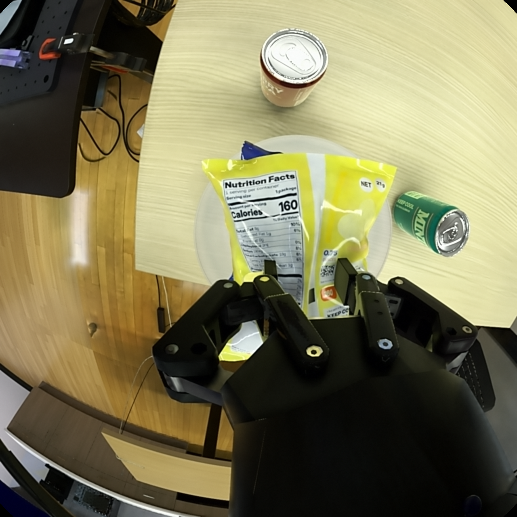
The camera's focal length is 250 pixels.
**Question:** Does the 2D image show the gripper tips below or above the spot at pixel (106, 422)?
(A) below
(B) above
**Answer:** (B) above

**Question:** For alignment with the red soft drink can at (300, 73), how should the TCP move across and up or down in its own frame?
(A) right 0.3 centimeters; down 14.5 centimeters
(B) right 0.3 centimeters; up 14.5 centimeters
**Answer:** (B) right 0.3 centimeters; up 14.5 centimeters

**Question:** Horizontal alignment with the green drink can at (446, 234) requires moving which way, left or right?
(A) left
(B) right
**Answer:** (B) right

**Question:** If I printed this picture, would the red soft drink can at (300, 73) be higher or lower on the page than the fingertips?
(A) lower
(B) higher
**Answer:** (B) higher

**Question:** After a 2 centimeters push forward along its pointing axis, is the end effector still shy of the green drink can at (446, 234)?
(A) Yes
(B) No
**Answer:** (A) Yes

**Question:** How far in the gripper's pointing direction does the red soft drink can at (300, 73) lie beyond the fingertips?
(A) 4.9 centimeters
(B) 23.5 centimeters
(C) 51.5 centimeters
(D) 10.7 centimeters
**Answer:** (A) 4.9 centimeters

